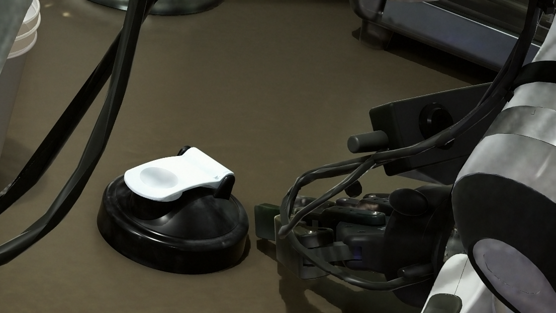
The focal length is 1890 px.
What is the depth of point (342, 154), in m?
1.356
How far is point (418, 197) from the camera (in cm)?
108.2
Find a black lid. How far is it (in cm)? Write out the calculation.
Location: (164, 194)
Endpoints: (112, 247), (233, 195)
Apparent span = √((233 - 112)² + (247 - 195)²) = 132 px
True span ≈ 8.6 cm
Distance from the camera = focal length · true span / apparent span = 1890 · 8.6 / 132 = 123.1 cm
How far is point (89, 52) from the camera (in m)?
1.406
